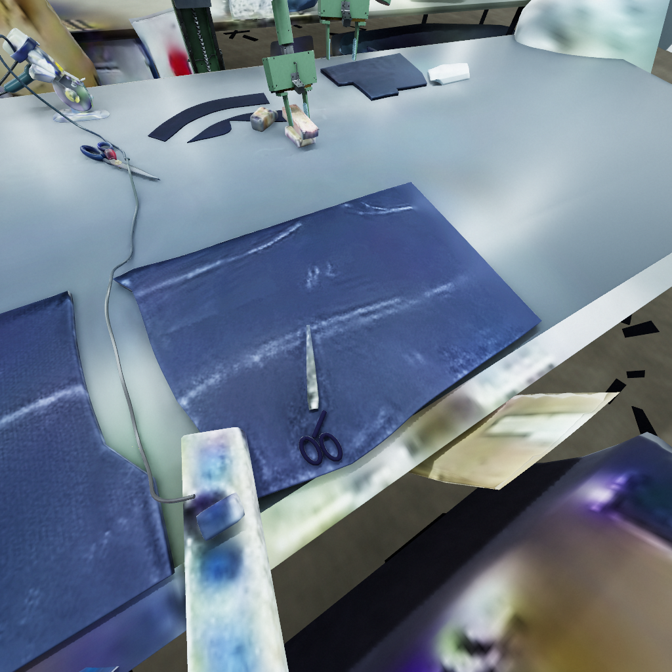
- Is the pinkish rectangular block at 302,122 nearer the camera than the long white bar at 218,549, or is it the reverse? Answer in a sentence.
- Out of the pinkish rectangular block at 302,122 and the long white bar at 218,549, closest to the camera is the long white bar.
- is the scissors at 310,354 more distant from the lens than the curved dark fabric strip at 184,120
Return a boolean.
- False
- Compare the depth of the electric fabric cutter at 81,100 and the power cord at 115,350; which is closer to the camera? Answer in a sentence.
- Between the electric fabric cutter at 81,100 and the power cord at 115,350, the one that comes first in depth is the power cord.
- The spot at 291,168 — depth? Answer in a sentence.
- The distance from the camera to the spot at 291,168 is 33.7 in.
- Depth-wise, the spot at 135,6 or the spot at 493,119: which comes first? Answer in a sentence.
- Between the spot at 135,6 and the spot at 493,119, the lens is nearest to the spot at 493,119.
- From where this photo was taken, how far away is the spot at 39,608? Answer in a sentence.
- The range from the camera to the spot at 39,608 is 14.5 in.
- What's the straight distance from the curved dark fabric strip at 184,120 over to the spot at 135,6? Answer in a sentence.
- Measured in 3D, the distance from the curved dark fabric strip at 184,120 to the spot at 135,6 is 55.6 in.
